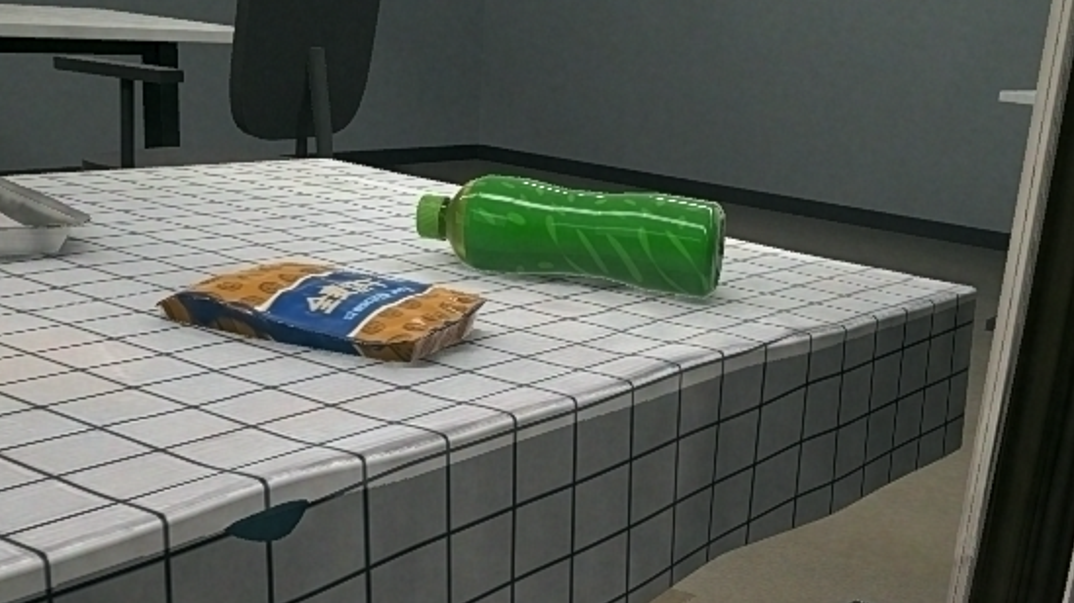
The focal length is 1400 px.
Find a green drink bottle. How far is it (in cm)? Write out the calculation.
Location: (576, 222)
Edges: (440, 215), (723, 251)
Size in the image = √((723 − 440)² + (251 − 215)²) = 285 px
Physical size ≈ 19.6 cm
Distance from the camera = focal length × physical size ÷ size in the image = 1400 × 19.6 ÷ 285 = 96.3 cm
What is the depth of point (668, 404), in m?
0.755
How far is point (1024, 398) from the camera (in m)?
1.357
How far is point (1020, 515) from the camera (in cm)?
137.1
